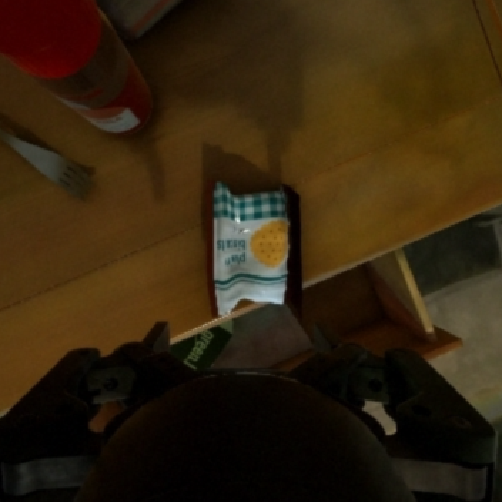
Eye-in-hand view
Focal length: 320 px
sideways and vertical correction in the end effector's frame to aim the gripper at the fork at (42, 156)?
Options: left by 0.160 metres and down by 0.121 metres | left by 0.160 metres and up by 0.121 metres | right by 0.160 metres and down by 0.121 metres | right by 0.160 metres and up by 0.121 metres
left by 0.160 metres and up by 0.121 metres
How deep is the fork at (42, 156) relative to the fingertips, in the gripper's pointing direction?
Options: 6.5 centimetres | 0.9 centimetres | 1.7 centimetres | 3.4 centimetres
6.5 centimetres
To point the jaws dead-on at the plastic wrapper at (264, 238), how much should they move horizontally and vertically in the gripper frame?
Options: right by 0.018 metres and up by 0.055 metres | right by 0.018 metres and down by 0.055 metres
right by 0.018 metres and up by 0.055 metres
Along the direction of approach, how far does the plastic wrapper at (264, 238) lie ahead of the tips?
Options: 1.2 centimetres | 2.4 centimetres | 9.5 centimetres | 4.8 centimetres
4.8 centimetres
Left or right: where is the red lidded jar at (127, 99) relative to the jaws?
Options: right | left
left
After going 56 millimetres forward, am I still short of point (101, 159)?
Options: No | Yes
Yes
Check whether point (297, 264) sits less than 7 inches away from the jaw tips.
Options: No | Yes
Yes
